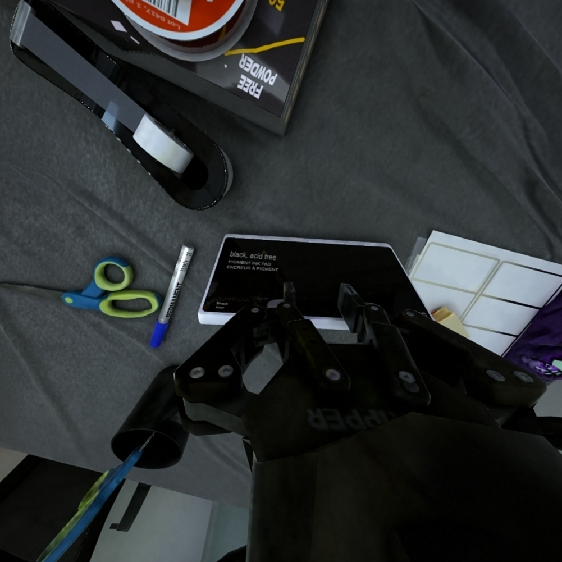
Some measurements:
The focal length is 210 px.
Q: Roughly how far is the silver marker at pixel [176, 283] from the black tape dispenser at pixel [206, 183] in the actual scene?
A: about 14.2 centimeters
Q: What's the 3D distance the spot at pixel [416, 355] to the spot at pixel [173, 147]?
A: about 22.4 centimeters
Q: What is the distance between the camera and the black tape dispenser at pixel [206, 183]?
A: about 17.7 centimeters
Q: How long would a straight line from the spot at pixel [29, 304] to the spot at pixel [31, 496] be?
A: about 106.0 centimeters
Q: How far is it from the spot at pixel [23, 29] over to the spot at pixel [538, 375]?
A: about 63.6 centimeters
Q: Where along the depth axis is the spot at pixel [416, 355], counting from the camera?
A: about 12.0 centimeters
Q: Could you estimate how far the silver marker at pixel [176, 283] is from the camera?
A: about 26.6 centimeters
